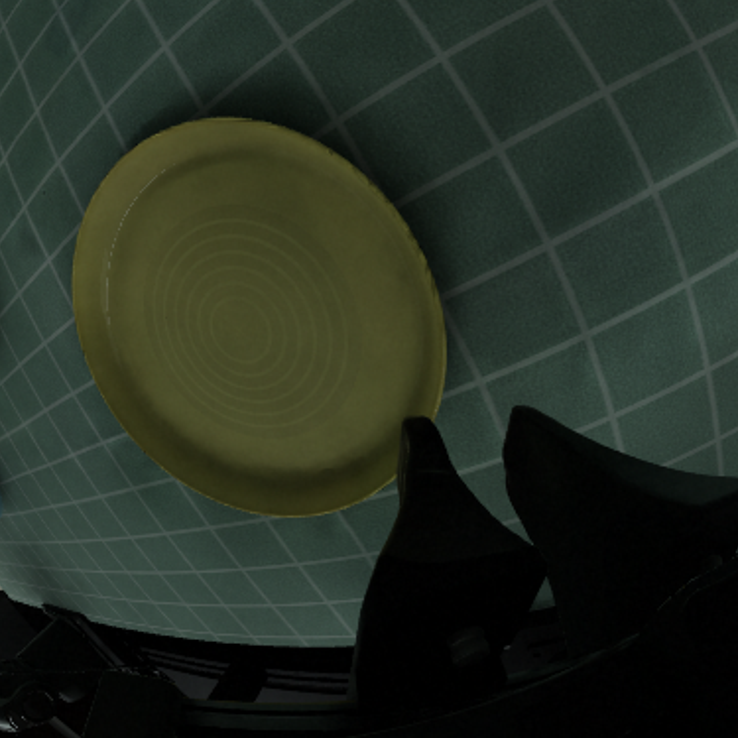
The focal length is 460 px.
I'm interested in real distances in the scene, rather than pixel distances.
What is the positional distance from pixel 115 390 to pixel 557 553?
0.222 metres

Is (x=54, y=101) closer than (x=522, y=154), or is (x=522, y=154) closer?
(x=522, y=154)

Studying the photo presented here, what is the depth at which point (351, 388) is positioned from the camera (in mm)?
196

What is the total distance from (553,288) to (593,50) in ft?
0.296

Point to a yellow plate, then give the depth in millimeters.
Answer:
(262,260), 181 millimeters

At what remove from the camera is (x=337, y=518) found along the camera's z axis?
9.29 inches

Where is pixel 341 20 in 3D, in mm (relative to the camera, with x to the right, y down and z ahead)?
(-6, -130, 137)

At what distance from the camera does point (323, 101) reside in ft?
0.499

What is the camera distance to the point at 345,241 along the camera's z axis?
0.170 m

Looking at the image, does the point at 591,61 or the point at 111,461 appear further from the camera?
the point at 111,461

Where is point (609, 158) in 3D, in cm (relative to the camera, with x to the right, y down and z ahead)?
(9.0, -7.1, 13.8)

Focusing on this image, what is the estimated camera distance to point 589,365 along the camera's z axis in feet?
0.562

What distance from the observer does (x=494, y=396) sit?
0.186 metres

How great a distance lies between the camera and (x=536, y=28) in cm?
12.3

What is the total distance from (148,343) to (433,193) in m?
0.158

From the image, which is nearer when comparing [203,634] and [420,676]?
[420,676]

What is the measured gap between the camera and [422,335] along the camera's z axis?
178 millimetres

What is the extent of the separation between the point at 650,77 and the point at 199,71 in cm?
18.2
